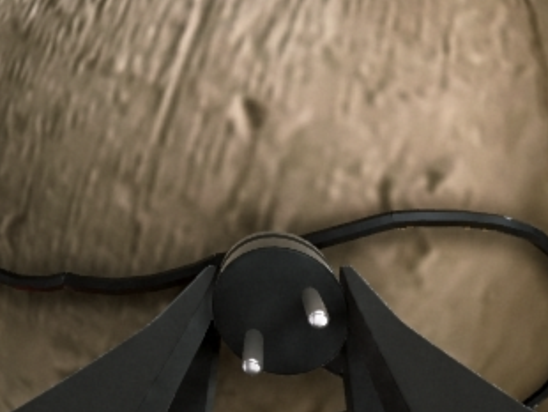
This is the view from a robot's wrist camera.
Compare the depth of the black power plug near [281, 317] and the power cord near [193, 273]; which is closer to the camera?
Should be the black power plug.

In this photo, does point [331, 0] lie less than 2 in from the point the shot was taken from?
no

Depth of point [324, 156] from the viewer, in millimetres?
About 123 mm.

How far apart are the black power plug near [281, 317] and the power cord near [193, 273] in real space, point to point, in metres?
My estimate is 0.040 m.

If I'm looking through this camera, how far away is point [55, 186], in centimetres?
It's 12.7 cm away.

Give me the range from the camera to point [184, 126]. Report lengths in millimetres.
Around 124 mm.

